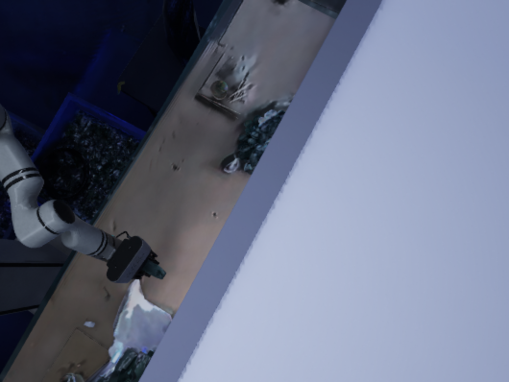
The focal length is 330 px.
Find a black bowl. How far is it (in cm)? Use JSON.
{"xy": [60, 158], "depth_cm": 126.4}
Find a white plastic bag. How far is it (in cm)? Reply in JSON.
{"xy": [144, 324], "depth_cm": 90.4}
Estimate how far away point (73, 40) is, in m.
1.897
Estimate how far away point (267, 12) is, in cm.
97.2
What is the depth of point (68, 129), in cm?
127.1
